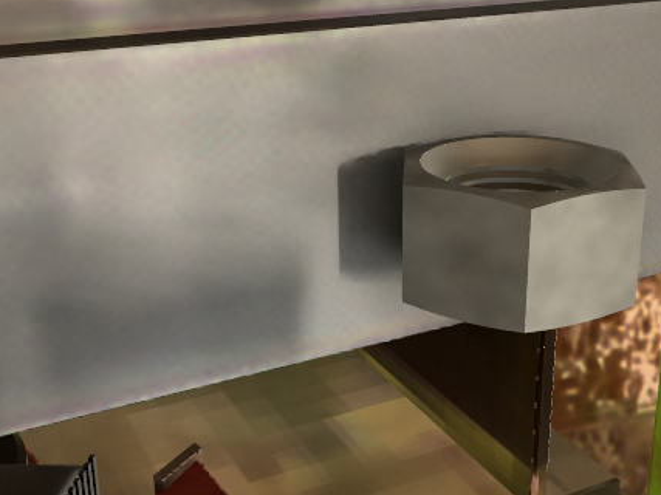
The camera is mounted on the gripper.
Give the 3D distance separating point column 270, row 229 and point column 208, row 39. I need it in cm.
2.9 cm
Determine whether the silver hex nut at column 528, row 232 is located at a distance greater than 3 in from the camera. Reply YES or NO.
YES
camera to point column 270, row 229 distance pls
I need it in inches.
5.7 in
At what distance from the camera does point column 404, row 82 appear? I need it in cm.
14.7 cm
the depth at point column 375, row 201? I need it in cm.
15.2 cm
